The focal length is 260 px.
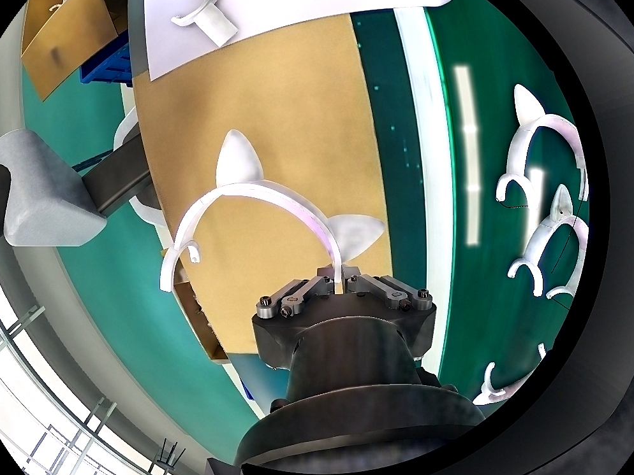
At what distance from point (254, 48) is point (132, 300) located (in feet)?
5.82

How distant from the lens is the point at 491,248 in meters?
0.30

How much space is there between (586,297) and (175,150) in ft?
1.15

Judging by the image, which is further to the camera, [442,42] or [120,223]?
[120,223]

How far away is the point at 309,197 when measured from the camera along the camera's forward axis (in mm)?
289

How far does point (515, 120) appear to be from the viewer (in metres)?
0.23

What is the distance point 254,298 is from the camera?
354mm

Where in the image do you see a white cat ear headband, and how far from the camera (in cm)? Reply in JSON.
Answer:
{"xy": [237, 152], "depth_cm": 19.5}

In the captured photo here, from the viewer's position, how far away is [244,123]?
262 millimetres

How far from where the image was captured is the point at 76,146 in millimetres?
1019

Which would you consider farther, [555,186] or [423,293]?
[555,186]

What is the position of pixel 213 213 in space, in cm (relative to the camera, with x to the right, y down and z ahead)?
(-12.9, -3.0, 30.9)

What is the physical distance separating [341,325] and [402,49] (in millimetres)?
275

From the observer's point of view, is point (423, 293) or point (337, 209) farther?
point (337, 209)

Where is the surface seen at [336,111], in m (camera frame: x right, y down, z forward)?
(0.020, -0.131, 0.249)

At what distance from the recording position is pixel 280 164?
10.92 inches

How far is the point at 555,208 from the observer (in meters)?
0.24

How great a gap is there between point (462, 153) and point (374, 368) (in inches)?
11.09
